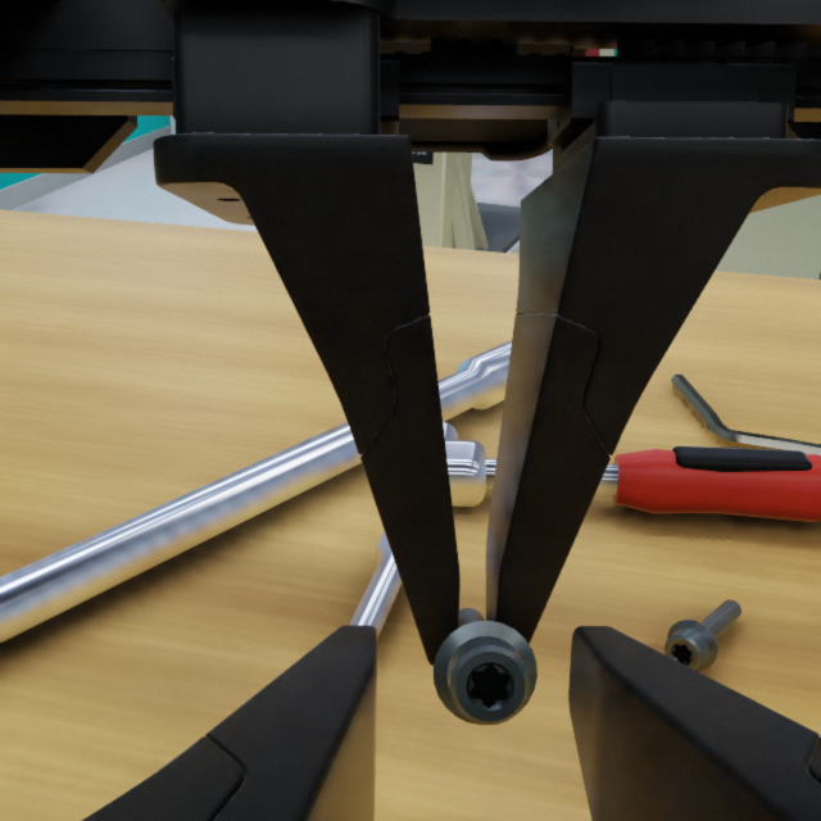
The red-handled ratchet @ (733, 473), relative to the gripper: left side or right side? right
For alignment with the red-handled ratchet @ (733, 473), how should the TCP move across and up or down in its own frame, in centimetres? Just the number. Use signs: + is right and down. +9.8, +3.1
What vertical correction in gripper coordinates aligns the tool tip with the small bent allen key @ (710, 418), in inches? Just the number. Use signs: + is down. +1.2
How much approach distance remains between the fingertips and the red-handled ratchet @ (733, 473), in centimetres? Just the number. 17.9
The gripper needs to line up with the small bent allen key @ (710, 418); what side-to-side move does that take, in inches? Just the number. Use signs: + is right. +4.5
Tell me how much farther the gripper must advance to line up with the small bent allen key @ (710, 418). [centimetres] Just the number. 24.9
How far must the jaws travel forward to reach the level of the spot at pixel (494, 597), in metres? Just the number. 0.023
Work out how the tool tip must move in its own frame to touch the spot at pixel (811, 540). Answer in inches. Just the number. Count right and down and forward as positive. +4.9, +2.0, +6.9
